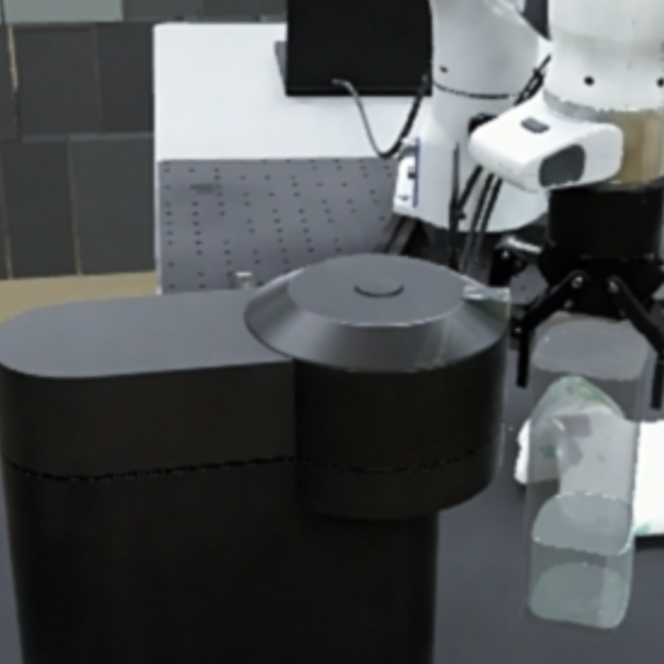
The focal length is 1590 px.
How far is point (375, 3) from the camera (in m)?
2.206
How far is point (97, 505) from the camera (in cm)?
86.3
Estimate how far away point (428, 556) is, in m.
0.955
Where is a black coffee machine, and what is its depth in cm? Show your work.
Position in the image: (259, 462)
Edges: (5, 501), (436, 594)
Apparent span = √((436 - 5)² + (594 - 501)²) = 441 px
Physical span ≈ 25.7 cm
Distance = focal length · physical span / apparent span = 1590 · 25.7 / 441 = 92.7 cm
